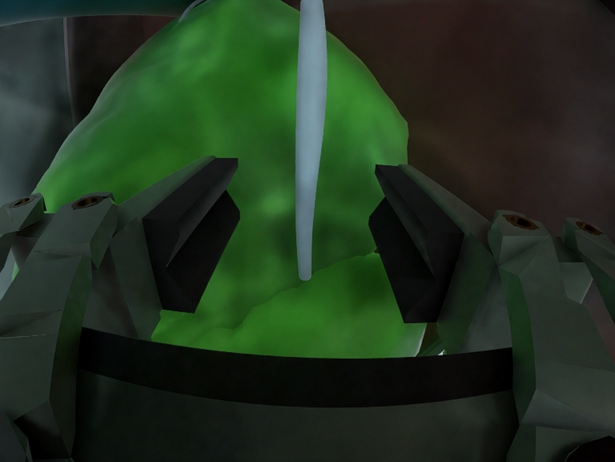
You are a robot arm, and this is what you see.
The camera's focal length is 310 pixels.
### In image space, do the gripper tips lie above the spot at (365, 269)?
Yes

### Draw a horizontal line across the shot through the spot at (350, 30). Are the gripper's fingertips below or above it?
Below

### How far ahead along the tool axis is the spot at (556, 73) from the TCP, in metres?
0.109 metres

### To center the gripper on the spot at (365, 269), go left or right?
Right

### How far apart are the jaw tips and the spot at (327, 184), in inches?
1.2 inches

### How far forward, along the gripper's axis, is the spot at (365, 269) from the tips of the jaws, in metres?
0.020 metres

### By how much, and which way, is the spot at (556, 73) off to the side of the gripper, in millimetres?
196 millimetres to the right

